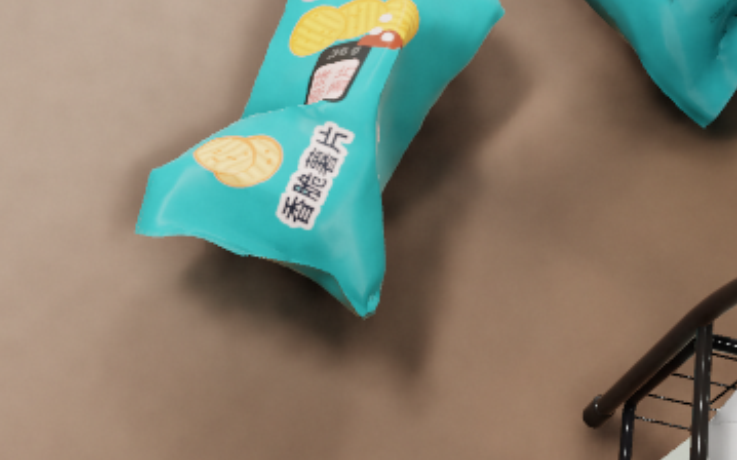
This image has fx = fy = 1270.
The black wire shelf located at (662, 366) lies at roughly 286 mm from the camera.
Looking at the turquoise chips bag located at (278, 181) and the spot at (536, 169), what sits nearer the lens is the turquoise chips bag located at (278, 181).
The spot at (56, 74) has a depth from the camera of 342 mm.
Depth-wise, of the spot at (144, 440) and the spot at (600, 253), the nearer is the spot at (144, 440).
The distance between the camera and the spot at (154, 54) comes out to 352 mm.
The depth of the spot at (407, 456) is 307 mm.
